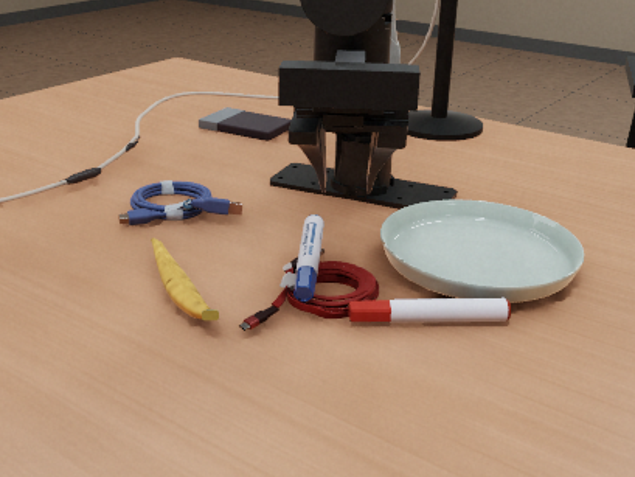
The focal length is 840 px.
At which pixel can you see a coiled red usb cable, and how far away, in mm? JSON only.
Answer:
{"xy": [351, 274], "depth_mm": 724}

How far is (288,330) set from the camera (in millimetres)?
655

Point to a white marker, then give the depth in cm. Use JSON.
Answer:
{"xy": [463, 311], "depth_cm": 66.3}

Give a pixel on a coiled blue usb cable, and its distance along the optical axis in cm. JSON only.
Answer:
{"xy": [143, 193], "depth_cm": 88.0}

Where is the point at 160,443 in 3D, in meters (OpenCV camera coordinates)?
(-0.098, 0.129, 0.526)

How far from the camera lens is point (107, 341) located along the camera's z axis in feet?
2.08

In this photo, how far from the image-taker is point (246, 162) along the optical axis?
100.3 centimetres

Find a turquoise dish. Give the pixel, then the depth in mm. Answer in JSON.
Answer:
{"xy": [416, 247], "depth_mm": 784}

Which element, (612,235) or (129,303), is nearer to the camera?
(129,303)

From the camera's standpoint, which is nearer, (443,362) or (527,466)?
(527,466)

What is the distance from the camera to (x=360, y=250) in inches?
31.05

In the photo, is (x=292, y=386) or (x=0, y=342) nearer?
(x=292, y=386)

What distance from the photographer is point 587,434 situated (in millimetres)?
550

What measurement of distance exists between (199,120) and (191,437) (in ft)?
2.14

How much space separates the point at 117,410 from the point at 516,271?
372 mm

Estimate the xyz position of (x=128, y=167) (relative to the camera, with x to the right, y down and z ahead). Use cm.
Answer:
(-22.3, -8.4, 97.8)

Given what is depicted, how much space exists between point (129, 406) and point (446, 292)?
0.28 metres

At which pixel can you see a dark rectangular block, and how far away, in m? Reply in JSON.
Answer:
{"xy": [244, 120], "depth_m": 1.116}

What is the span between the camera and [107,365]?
602 mm

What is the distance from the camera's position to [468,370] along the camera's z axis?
2.009 ft

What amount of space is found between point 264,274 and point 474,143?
0.46m

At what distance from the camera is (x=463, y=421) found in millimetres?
557

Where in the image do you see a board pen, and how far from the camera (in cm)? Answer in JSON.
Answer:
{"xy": [311, 254], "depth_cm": 70.8}
